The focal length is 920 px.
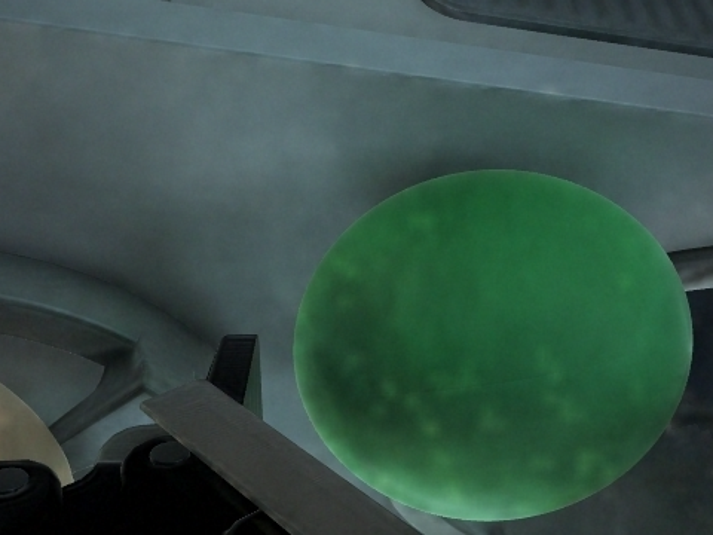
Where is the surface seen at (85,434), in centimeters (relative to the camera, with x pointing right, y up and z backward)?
(-5.9, -3.7, -20.0)

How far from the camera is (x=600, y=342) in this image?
140 millimetres

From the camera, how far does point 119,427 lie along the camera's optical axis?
0.198m

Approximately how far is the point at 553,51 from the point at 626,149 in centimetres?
2.5

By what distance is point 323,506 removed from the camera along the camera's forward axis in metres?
0.089

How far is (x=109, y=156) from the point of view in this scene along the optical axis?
0.573ft

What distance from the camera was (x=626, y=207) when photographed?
18.8cm

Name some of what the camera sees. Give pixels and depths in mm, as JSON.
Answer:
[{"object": "green ball", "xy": [453, 349], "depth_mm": 139}]

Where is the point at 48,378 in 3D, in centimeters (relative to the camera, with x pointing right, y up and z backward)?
(-7.7, -2.8, -22.9)

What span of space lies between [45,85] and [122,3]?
0.020 m

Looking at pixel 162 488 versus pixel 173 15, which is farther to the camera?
pixel 173 15

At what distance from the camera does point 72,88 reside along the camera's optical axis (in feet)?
0.533

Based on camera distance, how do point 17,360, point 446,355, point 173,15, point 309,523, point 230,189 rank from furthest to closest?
1. point 17,360
2. point 230,189
3. point 173,15
4. point 446,355
5. point 309,523

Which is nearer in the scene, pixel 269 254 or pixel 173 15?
pixel 173 15

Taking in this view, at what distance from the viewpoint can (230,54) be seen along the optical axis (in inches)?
6.22

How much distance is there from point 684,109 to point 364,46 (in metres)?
0.060

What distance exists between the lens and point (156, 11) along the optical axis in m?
0.161

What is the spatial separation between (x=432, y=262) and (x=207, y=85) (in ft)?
0.174
